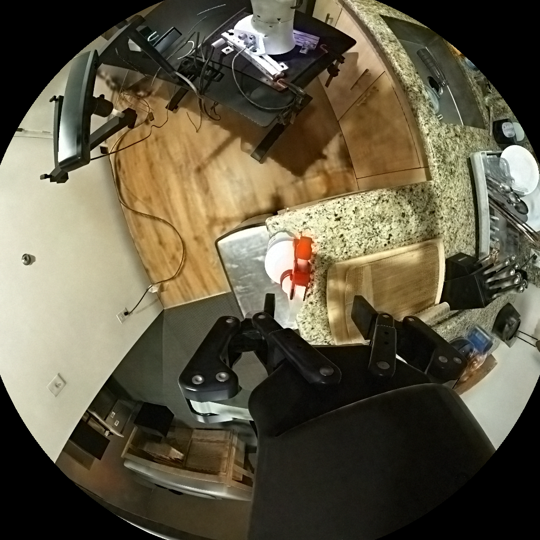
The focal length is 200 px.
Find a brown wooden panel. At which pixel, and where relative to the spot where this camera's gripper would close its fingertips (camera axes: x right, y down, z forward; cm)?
(373, 141), offset (46.3, -65.2, 57.1)

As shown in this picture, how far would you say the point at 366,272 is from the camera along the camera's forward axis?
1.638 feet

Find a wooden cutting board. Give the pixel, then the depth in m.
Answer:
(342, 336), 0.596 m

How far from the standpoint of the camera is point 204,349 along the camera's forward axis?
8.3 cm

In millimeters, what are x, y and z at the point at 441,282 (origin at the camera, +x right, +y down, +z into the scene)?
(610, 46, 527)

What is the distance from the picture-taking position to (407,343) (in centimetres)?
10.6

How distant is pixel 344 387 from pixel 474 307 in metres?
0.684

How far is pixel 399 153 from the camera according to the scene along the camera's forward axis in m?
0.589

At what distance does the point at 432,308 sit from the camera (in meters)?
0.522

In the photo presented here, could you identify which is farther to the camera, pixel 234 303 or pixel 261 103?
pixel 234 303

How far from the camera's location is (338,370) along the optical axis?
0.219 feet

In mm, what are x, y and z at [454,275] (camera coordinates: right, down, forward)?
(634, 17, 477)

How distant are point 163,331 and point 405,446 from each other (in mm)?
2047

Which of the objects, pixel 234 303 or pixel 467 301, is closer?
pixel 467 301

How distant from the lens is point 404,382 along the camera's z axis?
0.062 m

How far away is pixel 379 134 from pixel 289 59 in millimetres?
515

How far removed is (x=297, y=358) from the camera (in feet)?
0.247

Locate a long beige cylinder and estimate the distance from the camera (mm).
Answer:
(443, 306), 503 mm

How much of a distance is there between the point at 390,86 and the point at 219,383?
92.4 centimetres
